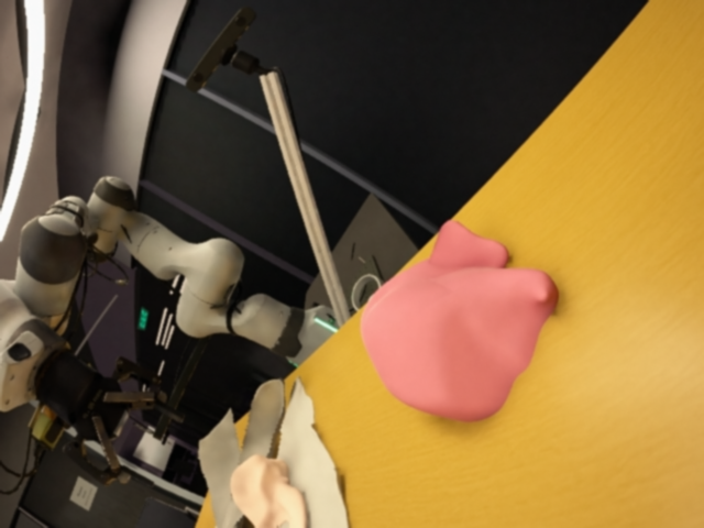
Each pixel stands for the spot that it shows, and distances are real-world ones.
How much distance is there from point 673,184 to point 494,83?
1.796 m

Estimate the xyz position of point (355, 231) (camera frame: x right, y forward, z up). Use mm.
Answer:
(17, 1405, 140)

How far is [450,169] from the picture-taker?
189.7 centimetres

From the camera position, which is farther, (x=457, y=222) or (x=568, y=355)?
(x=457, y=222)

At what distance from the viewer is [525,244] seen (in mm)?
220

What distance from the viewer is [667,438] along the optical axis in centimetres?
7.0

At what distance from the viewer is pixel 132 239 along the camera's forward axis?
0.657m

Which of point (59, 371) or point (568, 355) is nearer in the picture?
point (568, 355)

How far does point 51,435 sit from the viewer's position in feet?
0.810

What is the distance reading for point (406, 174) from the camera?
196.9cm

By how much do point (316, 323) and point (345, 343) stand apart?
289 millimetres

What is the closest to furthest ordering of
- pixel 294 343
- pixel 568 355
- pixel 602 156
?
pixel 568 355, pixel 602 156, pixel 294 343

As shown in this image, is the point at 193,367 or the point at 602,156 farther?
the point at 193,367

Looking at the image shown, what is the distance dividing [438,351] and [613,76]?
0.904 ft

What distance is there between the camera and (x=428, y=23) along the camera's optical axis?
53.66 inches

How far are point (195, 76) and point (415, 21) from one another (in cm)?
145.3

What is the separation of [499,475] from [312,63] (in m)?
1.947

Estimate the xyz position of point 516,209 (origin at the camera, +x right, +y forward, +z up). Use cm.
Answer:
(13.9, 25.1, 4.6)

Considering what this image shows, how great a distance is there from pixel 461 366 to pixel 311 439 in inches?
10.82

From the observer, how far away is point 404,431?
0.755 feet

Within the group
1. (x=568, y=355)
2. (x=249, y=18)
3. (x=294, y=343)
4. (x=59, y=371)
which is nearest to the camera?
(x=568, y=355)

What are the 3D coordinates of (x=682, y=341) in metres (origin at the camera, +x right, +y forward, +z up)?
(0.138, 0.084, -0.032)

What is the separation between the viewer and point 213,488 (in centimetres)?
44.1
